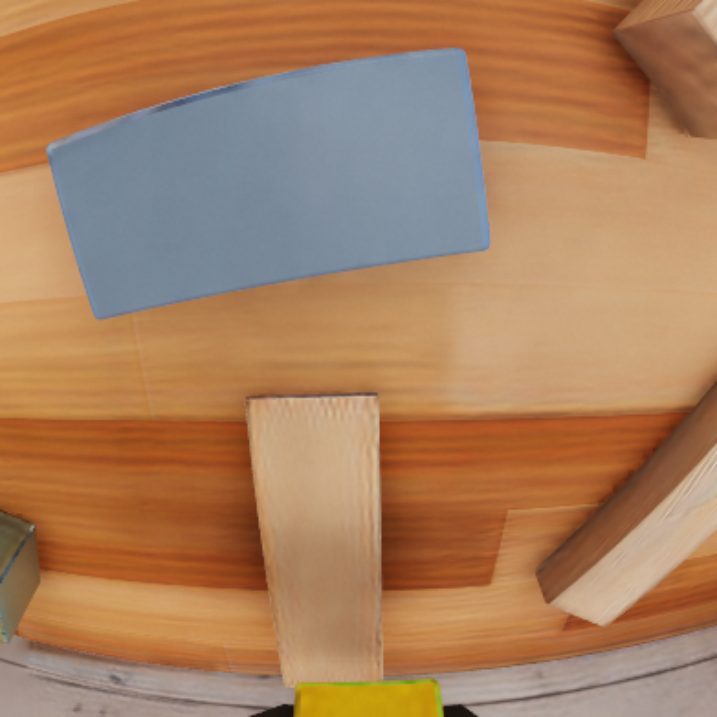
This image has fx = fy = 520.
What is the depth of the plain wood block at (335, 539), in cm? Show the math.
True size ≈ 2.8 cm
Endpoints: (262, 541), (381, 538)
Size in pixels = √((381 − 262)² + (541 − 538)²) = 119 px
Depth = focal length × true size ÷ size in pixels = 520 × 2.8 ÷ 119 = 12.2 cm
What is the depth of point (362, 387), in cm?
11.4
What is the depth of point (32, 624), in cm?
16.1
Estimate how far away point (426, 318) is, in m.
0.107
